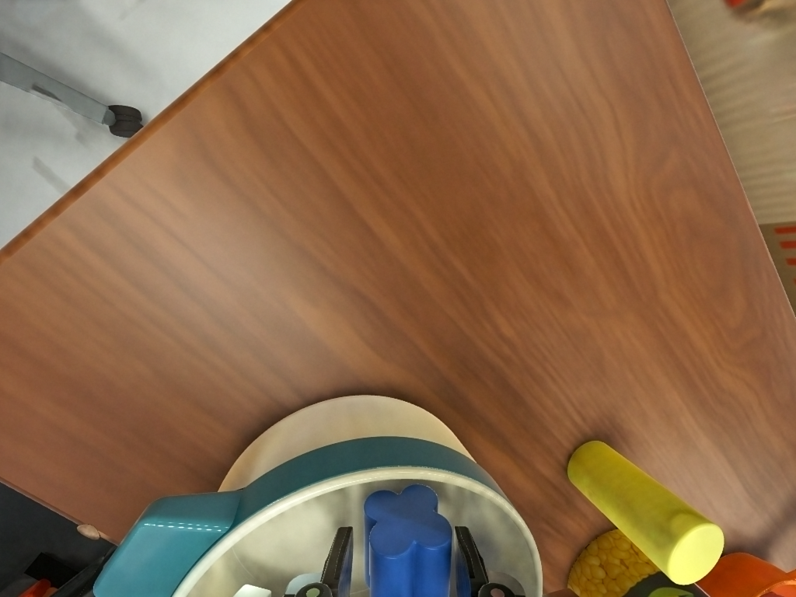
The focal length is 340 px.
What move in the plane at right angles to the fingers makes the tool tip face the spot at pixel [590, 573] head-on?
(1) right: 11.2cm, up: 4.5cm
(2) left: 11.2cm, down: 4.5cm
(3) right: 11.2cm, down: 4.5cm
(4) left: 11.2cm, up: 4.5cm
3
Robot: what's my move to the spot at pixel [537, 340] in my own frame, on all axes?
(1) right: 6.9cm, up: 9.2cm, forward: 1.1cm
(2) right: 6.9cm, down: 9.2cm, forward: 1.1cm
(3) left: 6.9cm, down: 9.2cm, forward: 1.1cm
(4) left: 6.9cm, up: 9.2cm, forward: 1.1cm
1
If the end effector should aim straight at the spot at pixel [773, 385], what in-plane move is needed?
(1) right: 24.8cm, up: 6.2cm
(2) right: 24.8cm, down: 6.2cm
(3) left: 24.8cm, up: 6.2cm
(4) left: 24.8cm, down: 6.2cm
1
Compute the depth of the spot at pixel [590, 573] in camera coordinates.
(1) 7.8cm
(2) 12.4cm
(3) 19.9cm
(4) 31.7cm
3
